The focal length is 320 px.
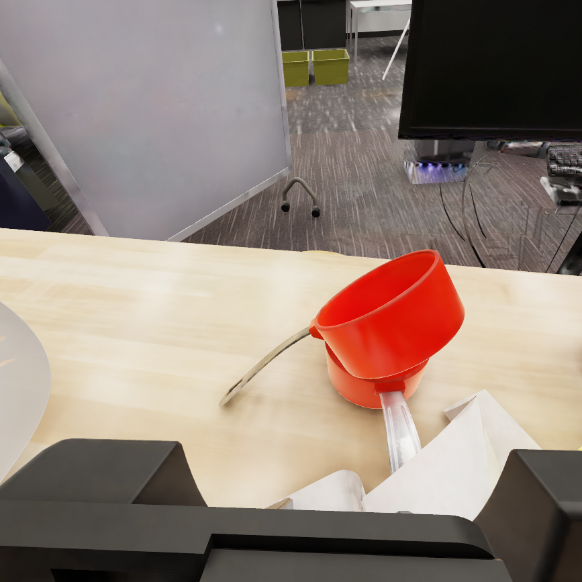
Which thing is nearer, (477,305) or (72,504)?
(72,504)

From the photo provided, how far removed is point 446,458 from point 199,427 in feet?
0.46

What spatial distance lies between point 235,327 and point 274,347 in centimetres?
3.8

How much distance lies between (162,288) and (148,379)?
94mm

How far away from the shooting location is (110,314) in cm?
27.9

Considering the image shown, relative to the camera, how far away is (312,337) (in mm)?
235

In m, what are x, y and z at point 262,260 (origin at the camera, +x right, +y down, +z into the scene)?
(-0.024, -0.027, 0.312)

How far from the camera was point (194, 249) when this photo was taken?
13.25 inches

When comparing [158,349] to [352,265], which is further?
[352,265]

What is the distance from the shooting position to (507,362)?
0.20 m

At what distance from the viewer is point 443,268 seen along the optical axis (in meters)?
0.14

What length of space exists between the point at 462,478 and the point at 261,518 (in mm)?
118

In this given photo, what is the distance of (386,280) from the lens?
19.7 centimetres

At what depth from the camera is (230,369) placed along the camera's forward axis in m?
0.22

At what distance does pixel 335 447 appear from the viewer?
17.4cm

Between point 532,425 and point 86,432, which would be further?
point 86,432

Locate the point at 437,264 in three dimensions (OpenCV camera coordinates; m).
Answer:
(0.067, -0.011, 0.139)
